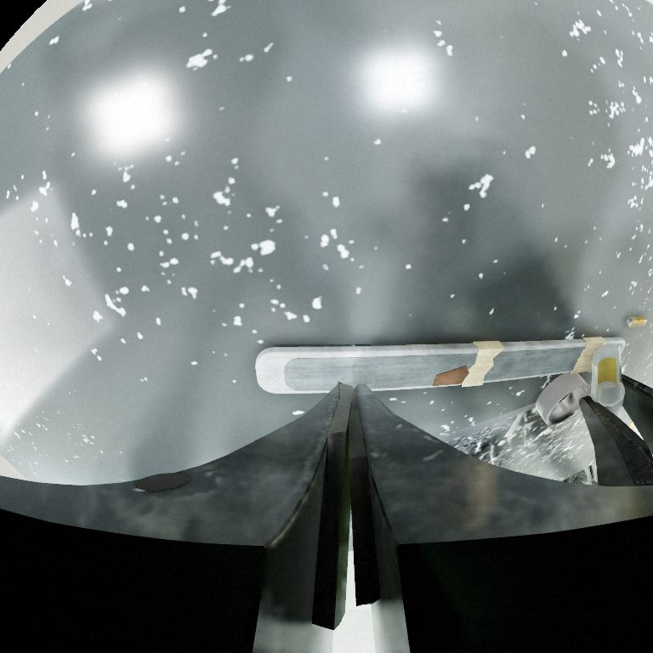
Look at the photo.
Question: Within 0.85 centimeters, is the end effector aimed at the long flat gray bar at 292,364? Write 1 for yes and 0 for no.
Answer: 0

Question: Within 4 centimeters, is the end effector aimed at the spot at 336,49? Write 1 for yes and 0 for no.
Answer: 0

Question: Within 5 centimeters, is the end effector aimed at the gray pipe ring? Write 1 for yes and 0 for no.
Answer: 0

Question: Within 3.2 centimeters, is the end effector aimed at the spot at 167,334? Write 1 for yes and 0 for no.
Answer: 0

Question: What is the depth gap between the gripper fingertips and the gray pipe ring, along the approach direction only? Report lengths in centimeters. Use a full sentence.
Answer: Counting only the direction the gripper points, the gray pipe ring is ahead of the jaw tips by 2.3 centimeters.

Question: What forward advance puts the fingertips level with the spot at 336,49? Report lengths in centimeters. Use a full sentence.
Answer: The approach-axis offset between the TCP and the spot at 336,49 is 2.7 centimeters.

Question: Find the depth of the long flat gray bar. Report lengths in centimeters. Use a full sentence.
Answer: In camera coordinates, the long flat gray bar has a depth of 10.2 centimeters.

